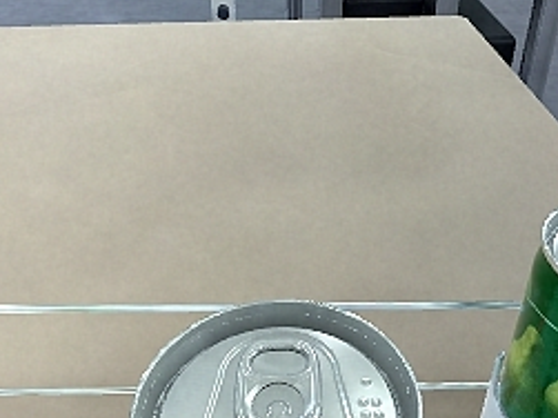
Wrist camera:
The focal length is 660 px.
Q1. In terms of distance to the camera, which is greater: the spot at pixel (341, 330) or the spot at pixel (252, 72)? Use a full sentence.
A1. Between the spot at pixel (252, 72) and the spot at pixel (341, 330), the one that lies farther from the camera is the spot at pixel (252, 72).

Q2. how far apart the spot at pixel (341, 330) and the spot at pixel (305, 387)
Use a full sentence.
A2. The spot at pixel (341, 330) and the spot at pixel (305, 387) are 0.018 m apart.

Q3. Which is closer: the spot at pixel (50, 163), the spot at pixel (305, 387)? Use a full sentence.
A3. Of the spot at pixel (50, 163) and the spot at pixel (305, 387), nearest the camera position is the spot at pixel (305, 387).

